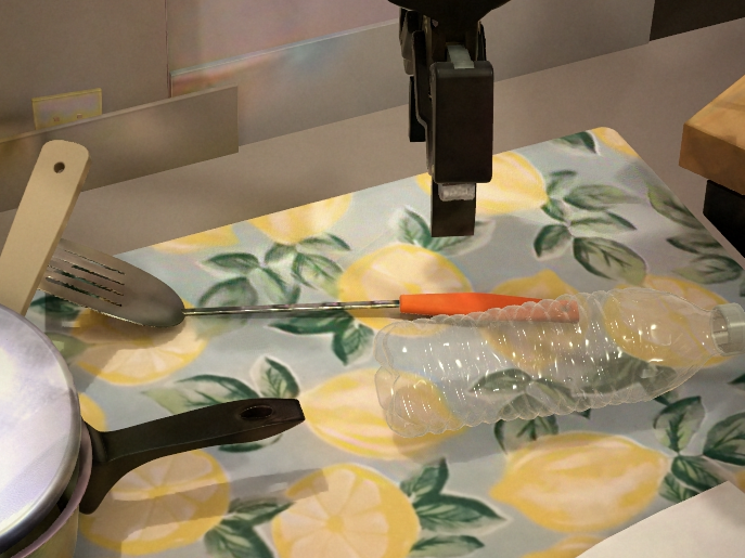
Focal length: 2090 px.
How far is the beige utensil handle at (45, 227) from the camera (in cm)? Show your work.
True size ~ 2.7 cm
Opposite edges: (15, 215), (62, 235)
Apparent size = sqrt((62 - 15)**2 + (235 - 215)**2) = 51 px
Depth = focal length * true size / apparent size = 2090 * 2.7 / 51 = 110.6 cm
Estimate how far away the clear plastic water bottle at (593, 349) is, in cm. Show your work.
True size ~ 18.9 cm
Opposite edges: (375, 385), (726, 328)
Apparent size = sqrt((726 - 375)**2 + (385 - 328)**2) = 356 px
Depth = focal length * true size / apparent size = 2090 * 18.9 / 356 = 111.0 cm
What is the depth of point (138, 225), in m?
2.422
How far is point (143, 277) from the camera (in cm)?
118.1
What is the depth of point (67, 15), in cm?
233.2
